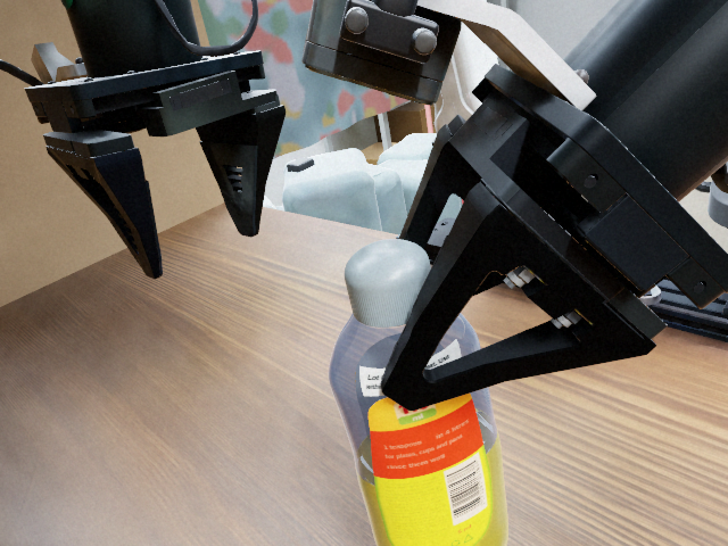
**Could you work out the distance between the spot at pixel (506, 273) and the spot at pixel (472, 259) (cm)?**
1.0 cm.

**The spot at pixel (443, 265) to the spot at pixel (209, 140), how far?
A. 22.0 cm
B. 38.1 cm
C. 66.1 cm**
A. 22.0 cm

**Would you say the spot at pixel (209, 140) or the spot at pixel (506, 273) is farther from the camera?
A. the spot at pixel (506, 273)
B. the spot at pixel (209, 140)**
B. the spot at pixel (209, 140)

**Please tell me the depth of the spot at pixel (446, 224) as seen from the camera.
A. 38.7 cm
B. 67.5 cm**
B. 67.5 cm

